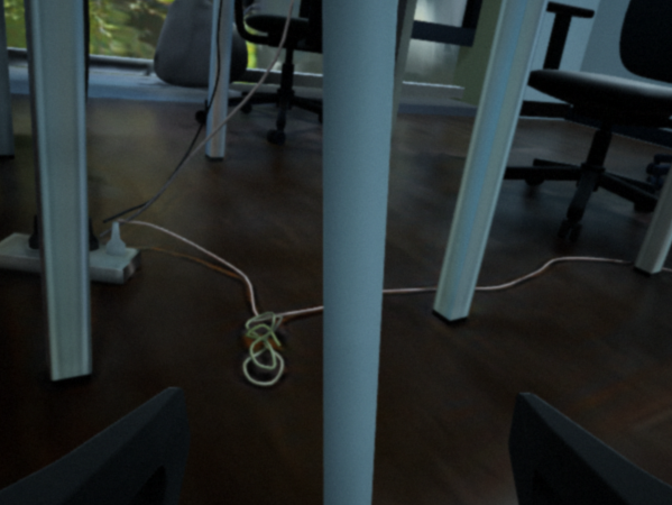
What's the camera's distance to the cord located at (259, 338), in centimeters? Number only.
88.4
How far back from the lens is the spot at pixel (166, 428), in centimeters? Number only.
10.1
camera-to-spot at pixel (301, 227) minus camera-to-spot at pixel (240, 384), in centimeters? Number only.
62.7
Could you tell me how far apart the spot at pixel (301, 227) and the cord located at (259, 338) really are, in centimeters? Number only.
59.6
